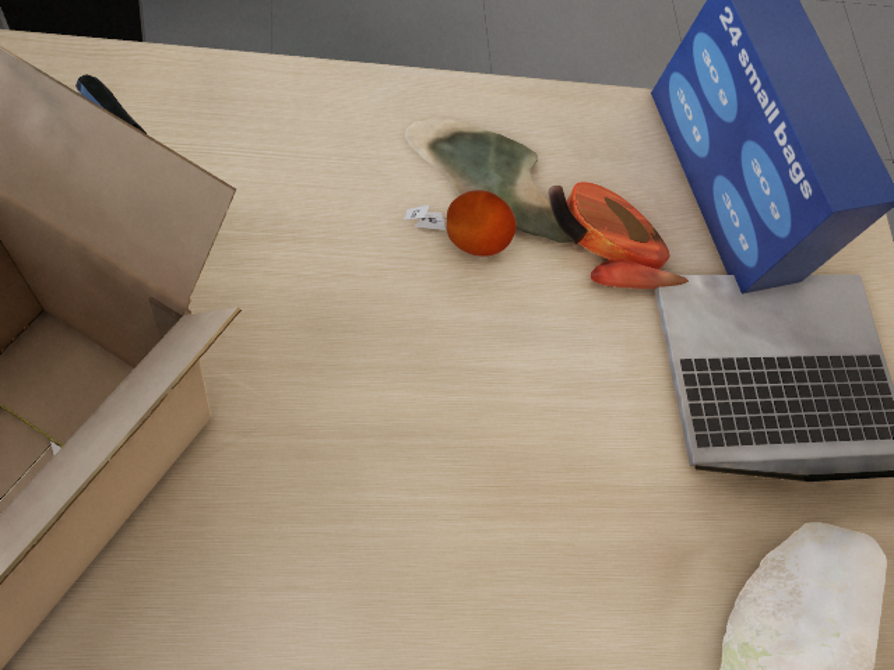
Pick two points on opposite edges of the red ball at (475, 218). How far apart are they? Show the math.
Actual span: about 7.8 cm
Edges: (455, 198), (505, 248)
Span in pixels = sqrt((505 - 455)^2 + (248 - 198)^2) = 71 px
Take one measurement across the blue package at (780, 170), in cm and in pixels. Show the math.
Actual span: about 32.1 cm
Edges: (700, 9), (826, 261)
Span in pixels = sqrt((826 - 700)^2 + (261 - 9)^2) = 282 px
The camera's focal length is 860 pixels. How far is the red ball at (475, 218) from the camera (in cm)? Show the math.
Depth = focal length * actual span / span in pixels = 860 * 7.8 / 71 = 94.5 cm
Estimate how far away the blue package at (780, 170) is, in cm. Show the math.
Depth = focal length * actual span / span in pixels = 860 * 32.1 / 282 = 97.9 cm
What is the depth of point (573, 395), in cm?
94.4
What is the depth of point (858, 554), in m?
0.84
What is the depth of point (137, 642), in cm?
77.5
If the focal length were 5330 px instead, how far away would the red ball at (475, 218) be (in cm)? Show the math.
Depth = focal length * actual span / span in pixels = 5330 * 7.8 / 71 = 585.5 cm
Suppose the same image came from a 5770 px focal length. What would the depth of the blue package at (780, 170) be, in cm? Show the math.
Depth = focal length * actual span / span in pixels = 5770 * 32.1 / 282 = 656.8 cm
